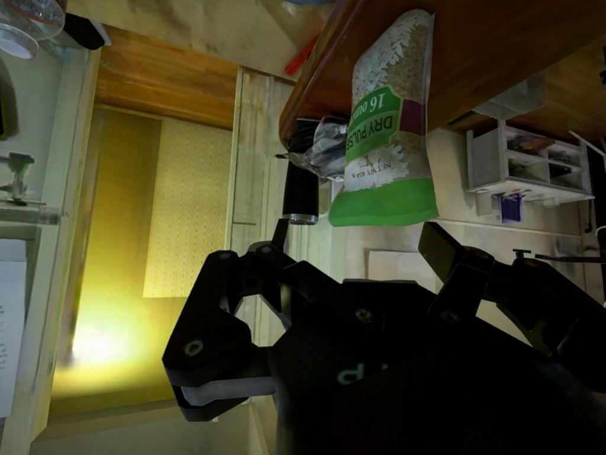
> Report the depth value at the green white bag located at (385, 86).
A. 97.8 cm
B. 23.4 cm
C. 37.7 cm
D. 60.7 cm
B
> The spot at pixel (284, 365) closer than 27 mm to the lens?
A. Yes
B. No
B
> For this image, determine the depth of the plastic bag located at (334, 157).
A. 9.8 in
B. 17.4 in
B
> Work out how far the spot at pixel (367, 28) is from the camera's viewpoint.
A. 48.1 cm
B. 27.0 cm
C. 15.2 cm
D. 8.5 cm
B
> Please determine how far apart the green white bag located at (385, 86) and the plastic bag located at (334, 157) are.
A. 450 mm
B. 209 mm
B
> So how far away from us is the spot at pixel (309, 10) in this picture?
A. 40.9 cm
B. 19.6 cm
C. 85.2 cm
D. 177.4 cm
A
